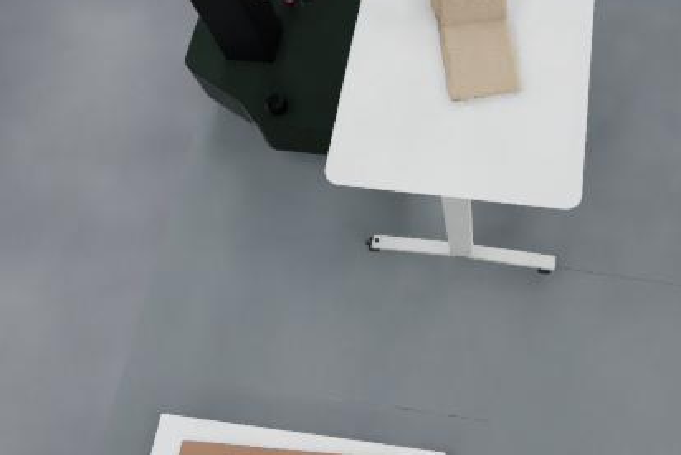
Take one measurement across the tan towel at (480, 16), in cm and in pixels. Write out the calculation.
Real span ≈ 17.3 cm
Opposite edges: (438, 22), (507, 13)
Span in the image = √((507 − 438)² + (22 − 13)²) = 70 px
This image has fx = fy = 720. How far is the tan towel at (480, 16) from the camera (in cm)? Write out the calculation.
Distance from the camera = focal length × real span / span in the image = 720 × 17.3 / 70 = 177.9 cm
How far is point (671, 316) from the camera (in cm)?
225.8
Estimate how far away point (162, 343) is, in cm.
238.8
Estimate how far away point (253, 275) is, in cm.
245.3
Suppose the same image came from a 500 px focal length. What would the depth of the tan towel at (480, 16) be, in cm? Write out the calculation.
Distance from the camera = focal length × real span / span in the image = 500 × 17.3 / 70 = 123.6 cm
